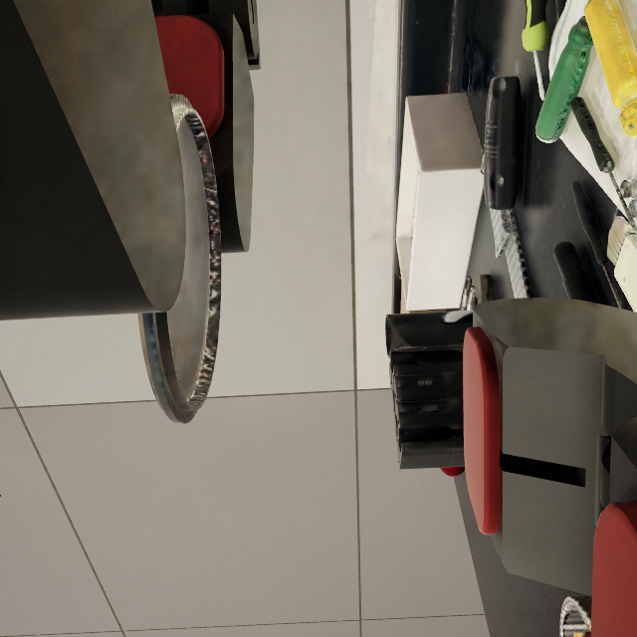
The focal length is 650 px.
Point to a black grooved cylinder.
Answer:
(505,191)

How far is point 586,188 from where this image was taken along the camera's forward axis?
11.88 inches

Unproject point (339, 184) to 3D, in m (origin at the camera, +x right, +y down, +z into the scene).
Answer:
(0.022, -0.139, 0.679)

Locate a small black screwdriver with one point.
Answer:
(596, 141)

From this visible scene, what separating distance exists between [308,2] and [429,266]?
254mm

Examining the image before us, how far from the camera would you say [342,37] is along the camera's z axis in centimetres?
59.0

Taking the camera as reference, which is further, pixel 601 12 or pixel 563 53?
pixel 563 53

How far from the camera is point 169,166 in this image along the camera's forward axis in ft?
0.227

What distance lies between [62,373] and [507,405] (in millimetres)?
815

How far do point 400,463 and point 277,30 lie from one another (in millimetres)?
424

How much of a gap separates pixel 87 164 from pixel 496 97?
37.5cm

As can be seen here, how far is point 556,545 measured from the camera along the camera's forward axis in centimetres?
10.1

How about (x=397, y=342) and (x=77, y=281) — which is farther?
(x=397, y=342)

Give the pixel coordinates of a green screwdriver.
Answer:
(579, 34)

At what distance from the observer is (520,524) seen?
10.4cm

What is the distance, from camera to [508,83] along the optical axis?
1.233 feet

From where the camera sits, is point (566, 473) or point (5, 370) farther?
point (5, 370)

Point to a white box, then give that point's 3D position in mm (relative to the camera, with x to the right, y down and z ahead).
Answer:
[434, 263], at (98, -47, 551)

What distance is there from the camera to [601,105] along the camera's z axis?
27.3 centimetres

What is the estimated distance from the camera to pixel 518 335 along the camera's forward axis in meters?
0.107

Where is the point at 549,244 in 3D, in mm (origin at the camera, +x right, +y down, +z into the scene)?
(125, -40, 355)
